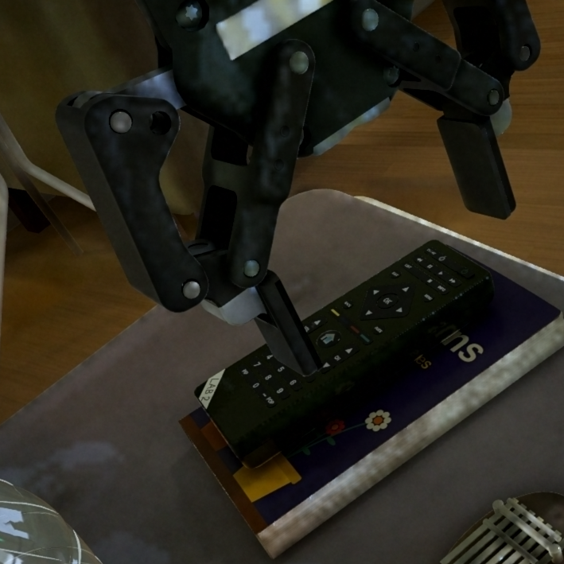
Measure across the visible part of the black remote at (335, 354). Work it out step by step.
Real span ≈ 15.8 cm
Edges: (219, 432), (474, 262)
Span in the image = √((474 − 219)² + (432 − 262)²) = 306 px
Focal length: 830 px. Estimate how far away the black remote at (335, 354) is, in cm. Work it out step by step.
Distance = focal length × real span ÷ span in the image = 830 × 15.8 ÷ 306 = 42.9 cm
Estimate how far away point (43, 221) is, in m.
2.00
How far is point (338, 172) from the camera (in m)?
1.76
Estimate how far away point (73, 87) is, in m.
1.43
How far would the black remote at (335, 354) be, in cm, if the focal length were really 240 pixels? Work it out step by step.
Distance = focal length × real span ÷ span in the image = 240 × 15.8 ÷ 306 = 12.4 cm
